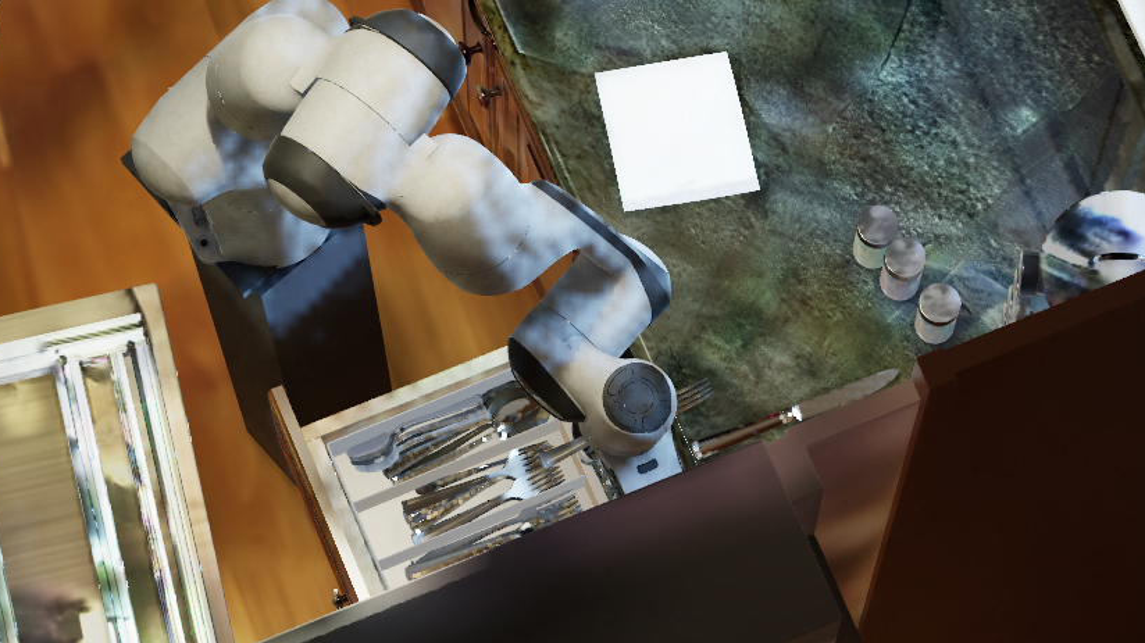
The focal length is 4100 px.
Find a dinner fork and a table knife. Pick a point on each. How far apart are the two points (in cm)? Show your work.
Dinner fork: at (467, 540), depth ≈ 442.3 cm
Table knife: at (717, 440), depth ≈ 431.2 cm
Gap across the image ≈ 28.9 cm
Depth gap = 442.3 - 431.2 = 11.1 cm
Straight-line distance = √(gap across the image² + depth gap²) = √(28.9² + 11.1²) = 31.0 cm
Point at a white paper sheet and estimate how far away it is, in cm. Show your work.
Pixel: (687, 142)
Edges: (663, 62), (691, 201)
Apparent size = √((691 - 663)² + (201 - 62)²) = 142 px
Actual size ≈ 15.9 cm
Depth = focal length · actual size / apparent size = 4100 · 15.9 / 142 = 459.1 cm
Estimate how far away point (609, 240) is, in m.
3.947
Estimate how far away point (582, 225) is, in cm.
389.9
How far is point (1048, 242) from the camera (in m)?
4.036
